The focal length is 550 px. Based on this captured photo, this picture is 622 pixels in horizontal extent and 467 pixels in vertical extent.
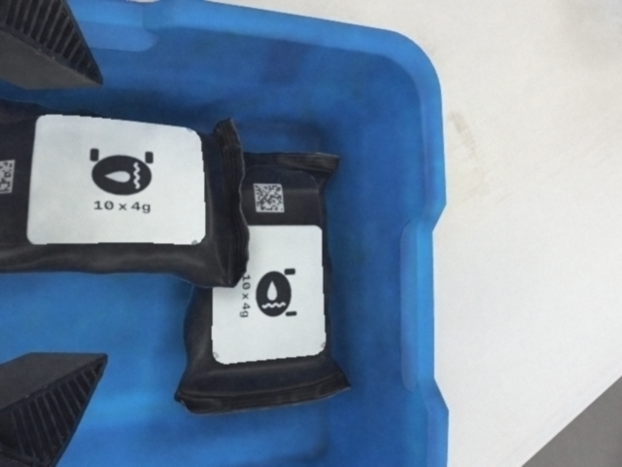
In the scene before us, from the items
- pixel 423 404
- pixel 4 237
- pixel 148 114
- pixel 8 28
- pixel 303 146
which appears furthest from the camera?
pixel 303 146

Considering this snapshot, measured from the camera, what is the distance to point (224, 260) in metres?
0.228

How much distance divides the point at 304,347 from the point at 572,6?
11.63 inches

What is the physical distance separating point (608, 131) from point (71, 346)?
368mm

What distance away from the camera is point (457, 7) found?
1.110 feet

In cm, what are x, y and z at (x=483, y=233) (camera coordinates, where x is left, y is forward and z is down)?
(-10.9, 34.8, 0.0)

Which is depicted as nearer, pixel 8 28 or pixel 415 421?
pixel 8 28

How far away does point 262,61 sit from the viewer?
0.765 feet

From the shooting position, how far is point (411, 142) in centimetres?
24.6

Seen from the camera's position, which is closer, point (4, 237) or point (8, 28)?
point (8, 28)

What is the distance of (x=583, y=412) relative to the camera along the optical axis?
1383 mm

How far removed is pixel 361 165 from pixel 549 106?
17.0 cm

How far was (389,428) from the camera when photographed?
26.2cm

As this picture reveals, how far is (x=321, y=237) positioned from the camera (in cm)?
27.2

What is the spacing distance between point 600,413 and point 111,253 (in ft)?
4.964

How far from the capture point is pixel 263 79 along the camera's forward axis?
248mm

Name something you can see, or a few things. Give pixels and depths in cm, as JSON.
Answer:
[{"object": "black packet", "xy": [94, 197], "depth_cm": 21.2}]

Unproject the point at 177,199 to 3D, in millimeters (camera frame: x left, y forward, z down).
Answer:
(54, 223, -14)
